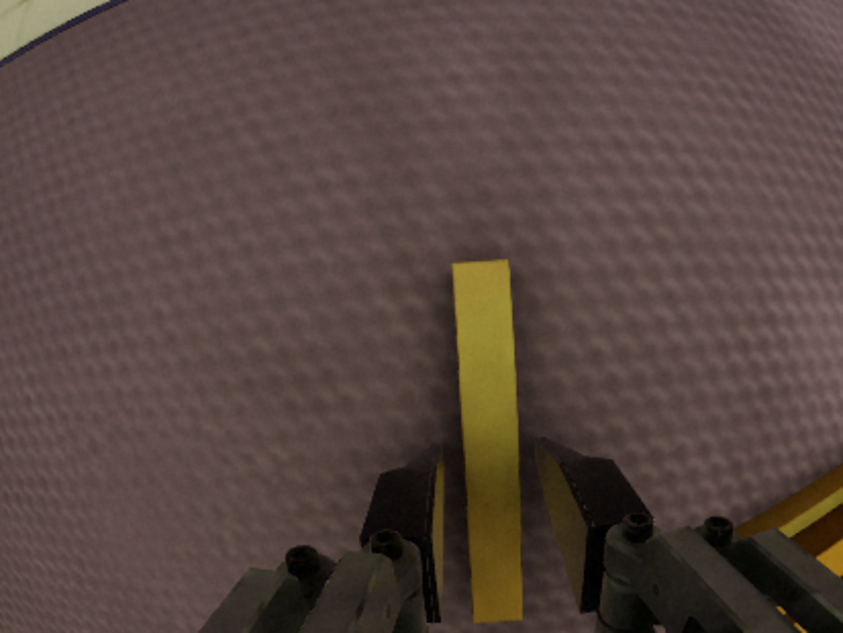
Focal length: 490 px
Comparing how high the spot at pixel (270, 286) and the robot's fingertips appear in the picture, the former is higher.
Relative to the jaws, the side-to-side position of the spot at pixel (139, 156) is 124 millimetres left.
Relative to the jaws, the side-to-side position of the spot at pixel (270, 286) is 67 millimetres left.
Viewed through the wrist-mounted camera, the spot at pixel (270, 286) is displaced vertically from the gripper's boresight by 46 millimetres up.
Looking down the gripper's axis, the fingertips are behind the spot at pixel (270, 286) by 16 millimetres.
